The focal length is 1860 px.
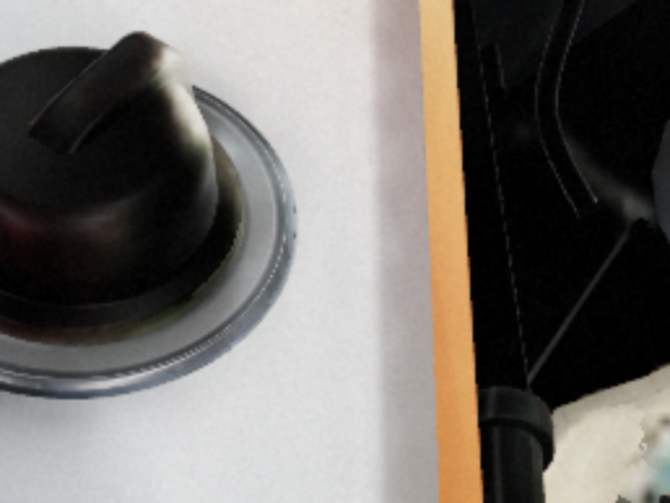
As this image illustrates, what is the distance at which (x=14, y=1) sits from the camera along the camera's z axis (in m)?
0.241

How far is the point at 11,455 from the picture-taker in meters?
0.195

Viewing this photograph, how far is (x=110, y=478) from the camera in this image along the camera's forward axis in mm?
194

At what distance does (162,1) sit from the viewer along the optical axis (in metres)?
0.243

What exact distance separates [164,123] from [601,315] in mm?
653

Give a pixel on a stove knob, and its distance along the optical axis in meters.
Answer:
[79,141], 0.202 meters

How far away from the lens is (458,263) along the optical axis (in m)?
0.233

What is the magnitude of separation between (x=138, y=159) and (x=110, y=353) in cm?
2.2

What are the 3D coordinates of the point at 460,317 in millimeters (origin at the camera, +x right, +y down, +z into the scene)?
(15, 8, 227)

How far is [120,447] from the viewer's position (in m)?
0.197

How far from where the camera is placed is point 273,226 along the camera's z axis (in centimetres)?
21.7

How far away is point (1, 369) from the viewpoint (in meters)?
0.200

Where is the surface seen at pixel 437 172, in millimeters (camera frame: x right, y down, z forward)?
(13, -10, 243)
